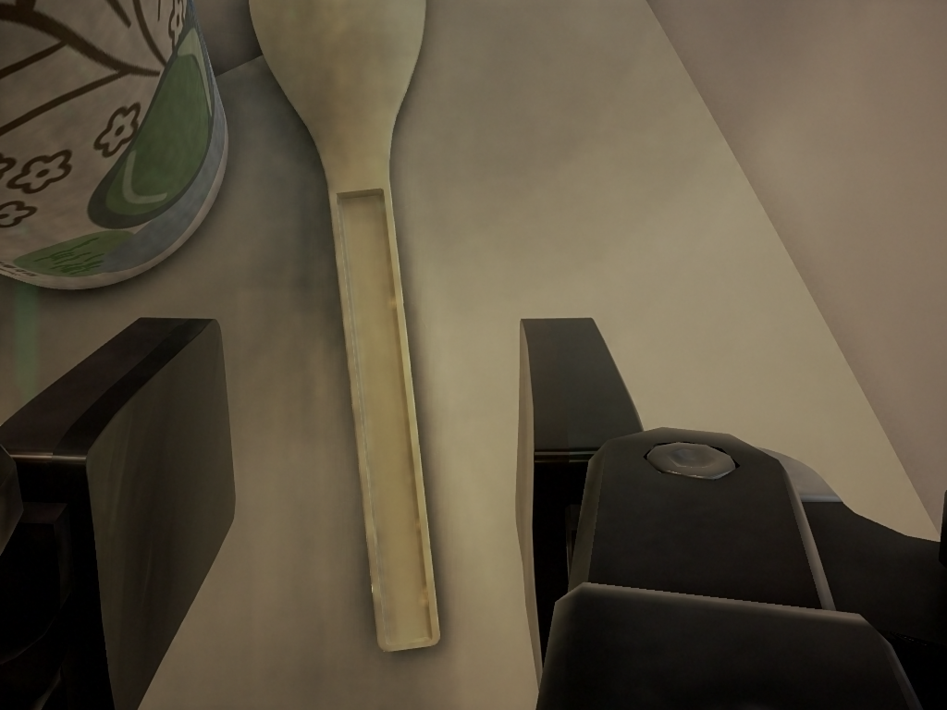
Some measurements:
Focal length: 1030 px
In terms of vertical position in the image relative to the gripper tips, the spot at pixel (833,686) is further down.
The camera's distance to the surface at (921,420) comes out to 20.2cm.
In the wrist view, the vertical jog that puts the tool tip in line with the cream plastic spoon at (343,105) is 2.4cm up.
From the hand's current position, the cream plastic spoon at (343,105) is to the left.
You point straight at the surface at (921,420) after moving 9.7cm to the right and 3.5cm down.
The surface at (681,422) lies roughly 10.6cm from the fingertips.
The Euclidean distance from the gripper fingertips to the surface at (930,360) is 14.0cm.
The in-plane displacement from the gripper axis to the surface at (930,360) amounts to 10.0cm to the right and 2.4cm down.
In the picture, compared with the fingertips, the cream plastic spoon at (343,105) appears higher.
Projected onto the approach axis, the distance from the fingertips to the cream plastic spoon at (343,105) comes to 10.8cm.
